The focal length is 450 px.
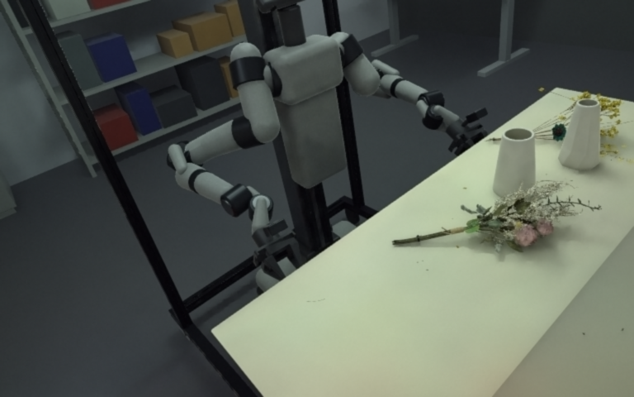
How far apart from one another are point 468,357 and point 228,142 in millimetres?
795

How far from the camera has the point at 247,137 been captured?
1.141m

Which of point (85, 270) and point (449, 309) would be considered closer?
point (449, 309)

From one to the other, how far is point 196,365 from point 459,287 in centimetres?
125.0

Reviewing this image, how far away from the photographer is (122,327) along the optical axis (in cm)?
189.4

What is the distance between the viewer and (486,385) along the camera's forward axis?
0.588 meters

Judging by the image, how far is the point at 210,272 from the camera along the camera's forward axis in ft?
6.868

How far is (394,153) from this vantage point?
272.0cm

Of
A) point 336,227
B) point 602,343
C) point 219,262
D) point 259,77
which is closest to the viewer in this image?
point 602,343

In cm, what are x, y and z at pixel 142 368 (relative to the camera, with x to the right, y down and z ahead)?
(-66.2, 64.3, 169.9)

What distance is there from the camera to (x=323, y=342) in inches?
27.07

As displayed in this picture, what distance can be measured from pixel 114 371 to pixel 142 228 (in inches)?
26.38

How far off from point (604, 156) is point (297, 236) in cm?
102.5

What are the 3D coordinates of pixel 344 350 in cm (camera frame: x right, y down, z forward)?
(4.1, 22.6, 67.0)

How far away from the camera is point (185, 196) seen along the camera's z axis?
272.1cm

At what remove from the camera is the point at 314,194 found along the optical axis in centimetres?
152.4

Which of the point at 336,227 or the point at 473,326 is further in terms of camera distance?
the point at 336,227

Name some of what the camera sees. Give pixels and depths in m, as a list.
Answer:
- yellow flower bouquet (604, 99): 0.968 m
- white vase (582, 157): 0.922 m
- white flower bouquet (521, 222): 0.766 m
